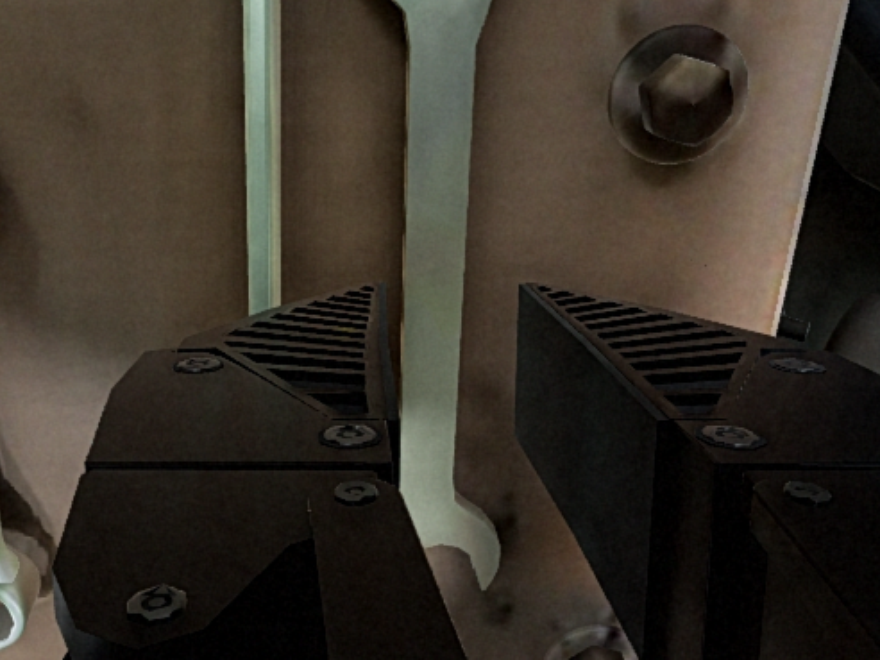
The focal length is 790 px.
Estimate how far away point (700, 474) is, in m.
0.064
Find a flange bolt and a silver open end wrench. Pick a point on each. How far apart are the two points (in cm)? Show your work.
Flange bolt: pixel (700, 86), depth ≈ 13.5 cm
Silver open end wrench: pixel (437, 29), depth ≈ 13.4 cm
Offset in the image plane ≈ 4.6 cm
Depth offset = 13.5 - 13.4 = 0.1 cm
Distance = √(offset in the image plane² + depth offset²) = √(4.6² + 0.1²) = 4.6 cm
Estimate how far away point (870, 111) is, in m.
0.563
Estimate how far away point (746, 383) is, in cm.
8.1
